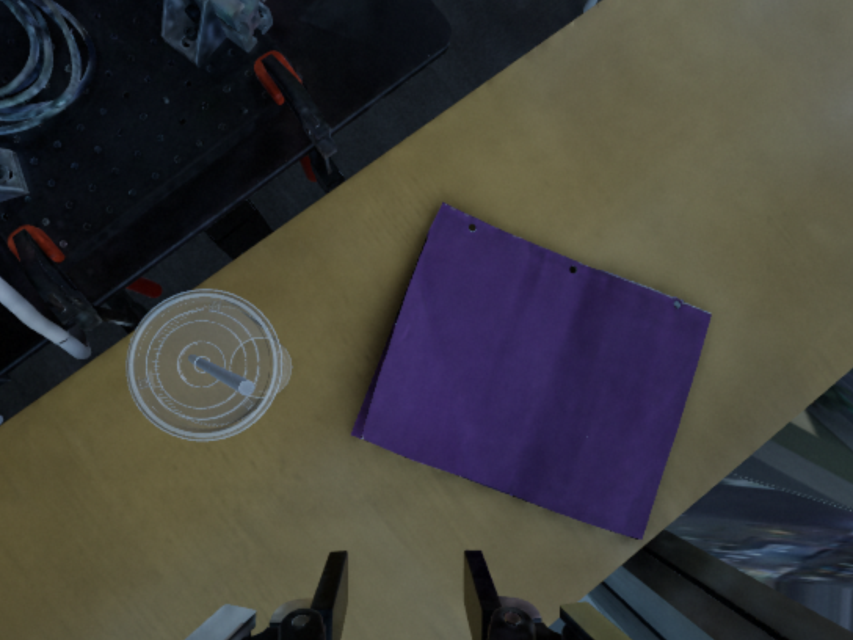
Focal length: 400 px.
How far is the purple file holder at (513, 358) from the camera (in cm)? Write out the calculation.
Actual size ≈ 29.0 cm
Opposite edges: (395, 318), (678, 427)
Apparent size = √((678 − 395)² + (427 − 318)²) = 303 px
Distance from the camera = focal length × actual size ÷ apparent size = 400 × 29.0 ÷ 303 = 38.3 cm
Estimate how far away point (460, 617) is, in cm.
37.7
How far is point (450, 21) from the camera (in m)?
1.164
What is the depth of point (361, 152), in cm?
113.4
